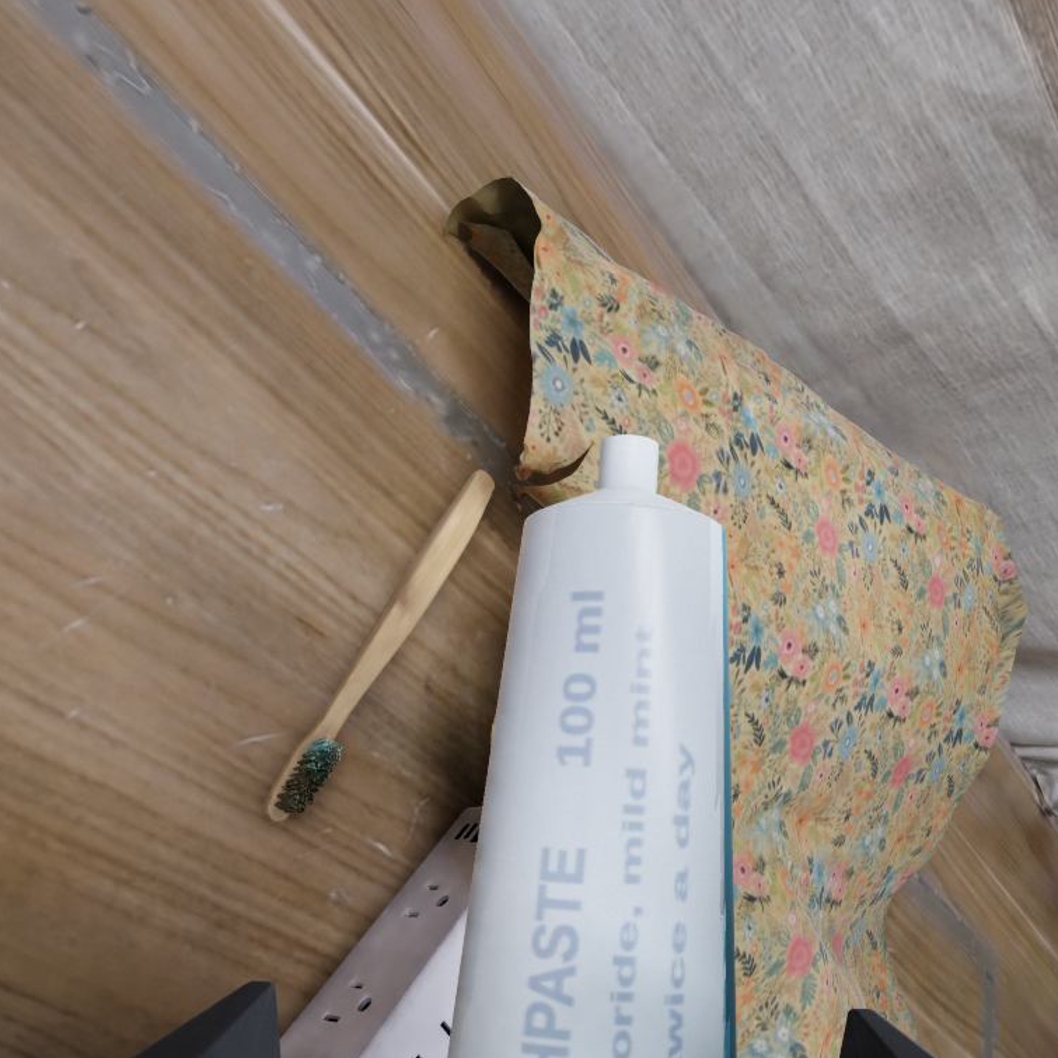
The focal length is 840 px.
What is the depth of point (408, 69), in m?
0.427
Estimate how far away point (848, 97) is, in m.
0.482
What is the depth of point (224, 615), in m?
0.298
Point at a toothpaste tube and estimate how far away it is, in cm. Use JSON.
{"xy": [568, 873], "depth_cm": 13.6}
